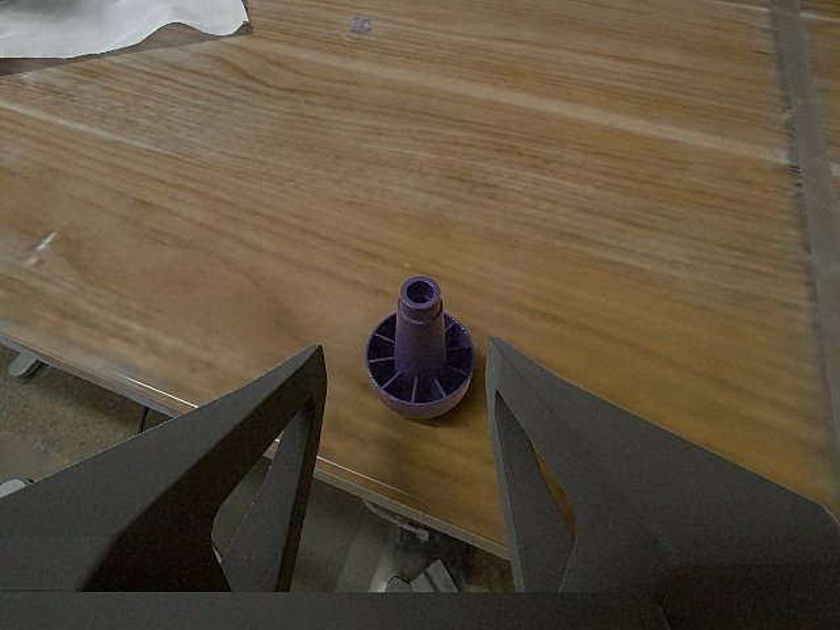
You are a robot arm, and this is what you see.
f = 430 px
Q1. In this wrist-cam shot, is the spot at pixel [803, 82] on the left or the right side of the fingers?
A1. right

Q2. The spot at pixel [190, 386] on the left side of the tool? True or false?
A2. True

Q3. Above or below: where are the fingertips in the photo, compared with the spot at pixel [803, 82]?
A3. The fingertips appear below the spot at pixel [803, 82] in the photo.

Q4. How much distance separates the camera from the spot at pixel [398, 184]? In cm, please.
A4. That's 20.7 centimeters.

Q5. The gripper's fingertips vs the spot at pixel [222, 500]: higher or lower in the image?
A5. The gripper's fingertips are higher in the image.

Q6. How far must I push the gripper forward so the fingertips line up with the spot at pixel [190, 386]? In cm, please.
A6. 2.3 centimeters more.

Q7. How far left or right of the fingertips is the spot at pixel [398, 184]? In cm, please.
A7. It comes to 0.6 centimeters to the left.

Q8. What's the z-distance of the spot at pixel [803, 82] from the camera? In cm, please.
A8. It's 25.6 centimeters away.

